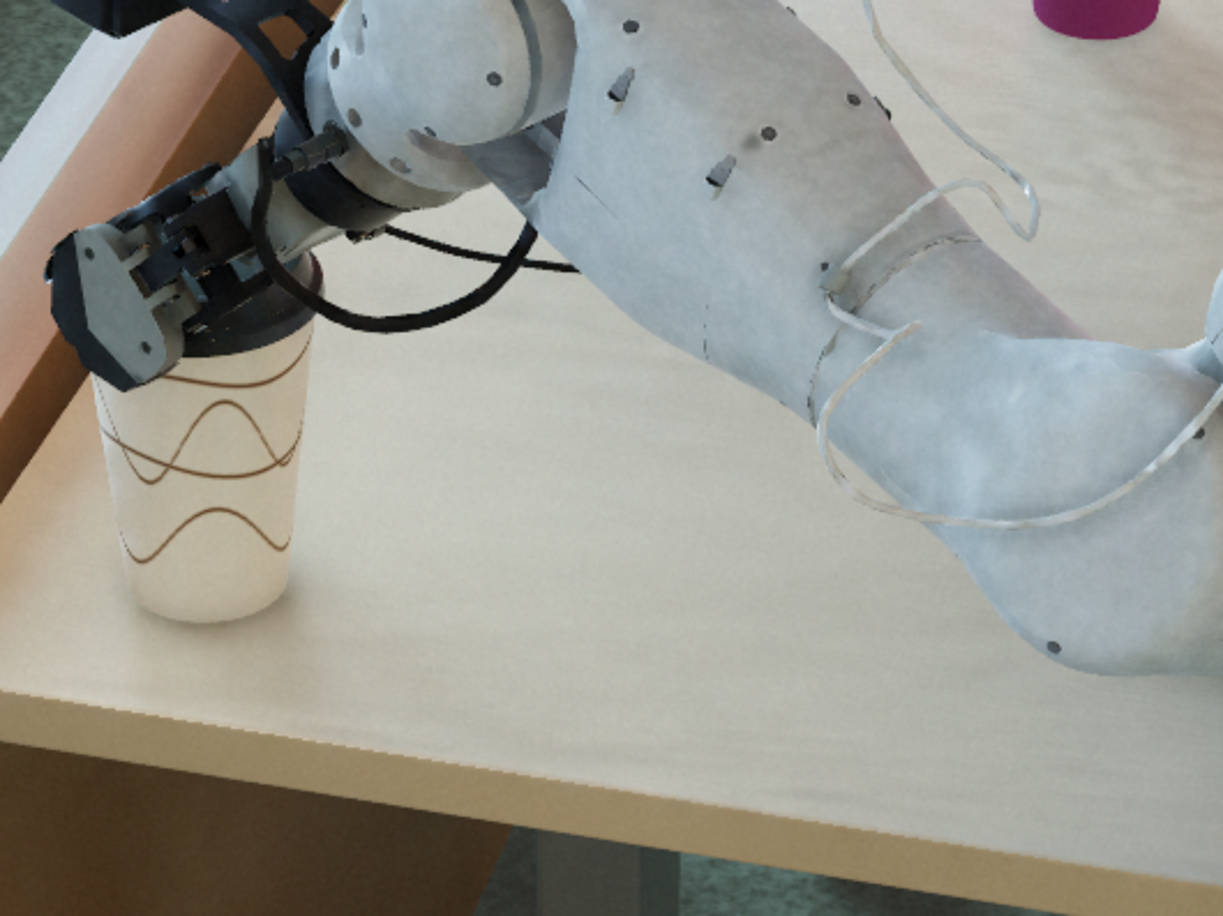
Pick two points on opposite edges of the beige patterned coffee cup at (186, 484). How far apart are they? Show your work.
Actual size ≈ 7.2 cm
Edge pixels: (113, 497), (299, 464)
Size in pixels = √((299 − 113)² + (497 − 464)²) = 189 px
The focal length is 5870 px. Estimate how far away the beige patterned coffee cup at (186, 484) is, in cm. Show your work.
Depth = focal length × actual size ÷ size in pixels = 5870 × 7.2 ÷ 189 = 223.6 cm
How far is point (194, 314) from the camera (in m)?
2.124
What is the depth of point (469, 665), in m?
2.231
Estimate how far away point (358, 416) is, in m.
2.379
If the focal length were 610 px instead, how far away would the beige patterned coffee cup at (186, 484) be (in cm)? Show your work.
Depth = focal length × actual size ÷ size in pixels = 610 × 7.2 ÷ 189 = 23.2 cm
